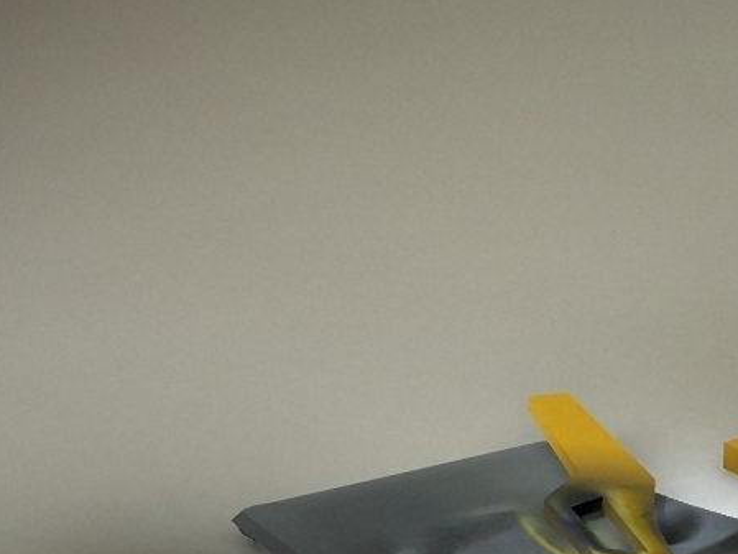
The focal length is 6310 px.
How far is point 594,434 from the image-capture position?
2517 mm

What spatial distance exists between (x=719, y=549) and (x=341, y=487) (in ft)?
0.502

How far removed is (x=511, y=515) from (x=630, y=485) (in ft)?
0.166

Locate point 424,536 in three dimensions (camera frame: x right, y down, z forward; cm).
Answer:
(2.2, 10.0, 244.3)

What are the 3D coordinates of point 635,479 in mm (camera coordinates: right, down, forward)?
(105, 79, 2483)

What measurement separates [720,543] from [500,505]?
0.087m

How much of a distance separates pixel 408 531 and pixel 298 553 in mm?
43

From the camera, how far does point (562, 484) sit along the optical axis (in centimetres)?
247.1

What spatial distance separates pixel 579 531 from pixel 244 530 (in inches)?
5.43

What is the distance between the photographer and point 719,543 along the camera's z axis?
8.055 feet

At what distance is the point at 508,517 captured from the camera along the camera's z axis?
245.9cm

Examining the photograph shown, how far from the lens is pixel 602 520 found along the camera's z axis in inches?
96.91

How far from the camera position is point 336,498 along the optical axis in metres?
2.475

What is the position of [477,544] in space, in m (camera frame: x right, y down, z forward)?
(0.042, 0.103, 2.434)

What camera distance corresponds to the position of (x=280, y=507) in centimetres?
247.1

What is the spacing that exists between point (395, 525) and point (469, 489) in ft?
0.142

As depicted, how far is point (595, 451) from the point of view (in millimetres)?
2503

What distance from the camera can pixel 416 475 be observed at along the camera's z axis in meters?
2.494
